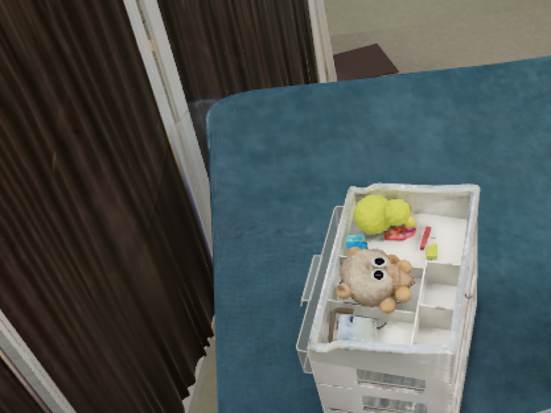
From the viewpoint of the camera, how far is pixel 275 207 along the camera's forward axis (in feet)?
4.78

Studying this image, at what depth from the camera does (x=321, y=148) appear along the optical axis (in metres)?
1.51

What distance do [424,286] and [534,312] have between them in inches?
10.28

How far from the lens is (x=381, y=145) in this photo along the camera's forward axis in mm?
1502

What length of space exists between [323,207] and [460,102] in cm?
27.9

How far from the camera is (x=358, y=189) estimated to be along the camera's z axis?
3.902ft

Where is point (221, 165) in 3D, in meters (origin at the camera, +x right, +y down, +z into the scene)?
(-0.079, -0.061, 1.517)

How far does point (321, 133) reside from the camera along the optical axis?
1.53 metres

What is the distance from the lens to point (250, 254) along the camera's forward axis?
4.646 feet

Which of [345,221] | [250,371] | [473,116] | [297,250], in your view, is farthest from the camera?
[473,116]

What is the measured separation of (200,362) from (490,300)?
81.6cm

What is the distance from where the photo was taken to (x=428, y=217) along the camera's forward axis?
1.18m

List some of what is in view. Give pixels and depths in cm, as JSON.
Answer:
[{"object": "plush keychain", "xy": [361, 281], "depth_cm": 107.4}]

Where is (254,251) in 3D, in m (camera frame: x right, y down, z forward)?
(-0.028, 0.062, 1.418)

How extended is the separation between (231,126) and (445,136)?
0.32m

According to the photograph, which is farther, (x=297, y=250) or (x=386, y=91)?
(x=386, y=91)

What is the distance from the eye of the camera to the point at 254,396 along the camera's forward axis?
1287mm

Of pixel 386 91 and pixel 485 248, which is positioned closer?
pixel 485 248
